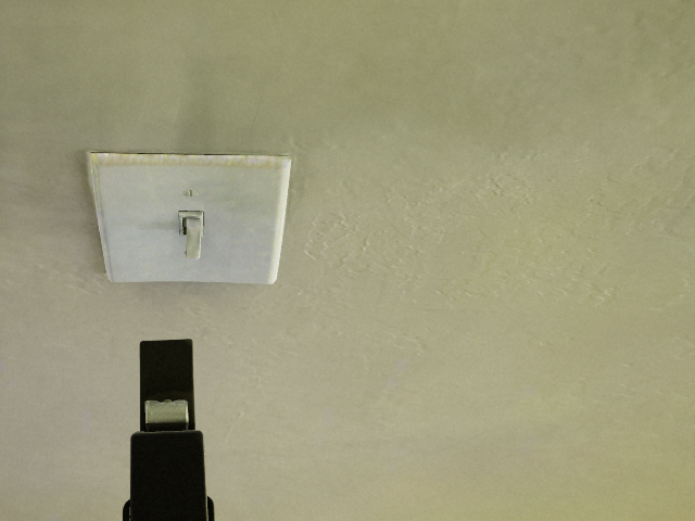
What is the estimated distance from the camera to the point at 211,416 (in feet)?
2.955

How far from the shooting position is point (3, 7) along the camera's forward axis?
48.6cm

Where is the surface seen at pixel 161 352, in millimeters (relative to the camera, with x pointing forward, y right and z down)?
(582, -74, 36)

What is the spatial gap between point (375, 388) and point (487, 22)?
390 millimetres

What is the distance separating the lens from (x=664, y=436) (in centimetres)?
97.3

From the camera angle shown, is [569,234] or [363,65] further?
[569,234]

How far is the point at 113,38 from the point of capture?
50.6cm

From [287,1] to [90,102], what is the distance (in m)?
0.099

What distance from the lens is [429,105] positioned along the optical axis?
0.556 meters

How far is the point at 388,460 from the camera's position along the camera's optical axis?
3.298 ft

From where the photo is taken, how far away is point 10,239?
65.4cm

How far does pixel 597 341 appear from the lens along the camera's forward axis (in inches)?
31.40

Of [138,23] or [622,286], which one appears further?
[622,286]

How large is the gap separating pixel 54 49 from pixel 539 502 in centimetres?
71.3

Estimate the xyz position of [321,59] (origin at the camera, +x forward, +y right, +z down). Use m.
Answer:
(0.523, -0.009, -0.072)

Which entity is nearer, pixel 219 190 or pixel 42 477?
pixel 219 190

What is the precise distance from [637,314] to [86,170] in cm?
31.3
